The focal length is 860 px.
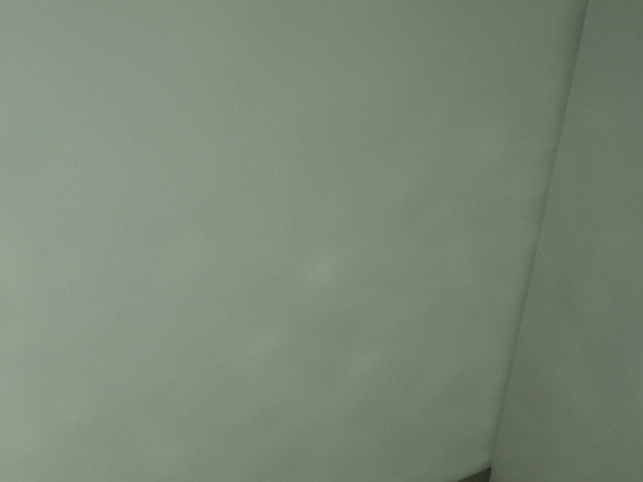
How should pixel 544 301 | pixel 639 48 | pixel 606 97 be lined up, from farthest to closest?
pixel 544 301 > pixel 606 97 > pixel 639 48

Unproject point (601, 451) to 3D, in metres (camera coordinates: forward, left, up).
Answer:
(2.048, -0.659, -0.496)

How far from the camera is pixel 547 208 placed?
1993mm

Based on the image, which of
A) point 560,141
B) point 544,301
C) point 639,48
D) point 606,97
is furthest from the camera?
point 544,301

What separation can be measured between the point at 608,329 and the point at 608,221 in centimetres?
25.4

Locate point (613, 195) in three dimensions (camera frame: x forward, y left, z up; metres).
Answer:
(1.783, -0.598, 0.093)

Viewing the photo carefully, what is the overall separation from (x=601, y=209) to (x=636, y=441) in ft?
1.733

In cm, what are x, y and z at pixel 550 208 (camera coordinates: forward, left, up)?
(198.1, -52.3, 7.5)

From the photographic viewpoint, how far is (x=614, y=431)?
1.982m

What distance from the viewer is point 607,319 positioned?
1901mm

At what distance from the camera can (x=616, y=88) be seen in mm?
1696

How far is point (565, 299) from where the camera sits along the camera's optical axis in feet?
6.631

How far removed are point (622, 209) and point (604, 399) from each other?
1.578 feet

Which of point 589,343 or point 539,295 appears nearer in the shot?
point 589,343

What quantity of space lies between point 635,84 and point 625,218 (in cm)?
27.9

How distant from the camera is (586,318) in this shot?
1.968 m

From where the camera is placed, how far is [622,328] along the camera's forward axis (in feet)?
6.119

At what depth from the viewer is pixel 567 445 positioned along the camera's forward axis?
2.168 meters

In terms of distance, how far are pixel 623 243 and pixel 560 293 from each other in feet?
0.896

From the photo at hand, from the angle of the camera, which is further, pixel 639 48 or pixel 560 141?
pixel 560 141

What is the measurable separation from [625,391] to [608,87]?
0.669 metres

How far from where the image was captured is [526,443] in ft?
7.694

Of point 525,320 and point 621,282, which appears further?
point 525,320
